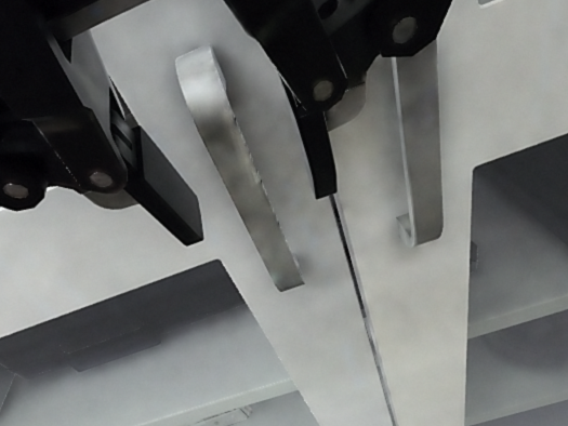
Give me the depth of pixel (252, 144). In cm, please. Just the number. 15.3
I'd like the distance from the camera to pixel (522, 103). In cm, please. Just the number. 16.0
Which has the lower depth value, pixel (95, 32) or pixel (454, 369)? pixel (95, 32)
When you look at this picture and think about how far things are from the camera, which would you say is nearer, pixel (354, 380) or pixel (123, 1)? pixel (123, 1)
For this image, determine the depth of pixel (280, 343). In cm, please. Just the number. 22.2
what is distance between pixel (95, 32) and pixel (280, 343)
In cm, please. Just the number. 18.5
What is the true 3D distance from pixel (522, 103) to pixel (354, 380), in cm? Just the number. 20.6
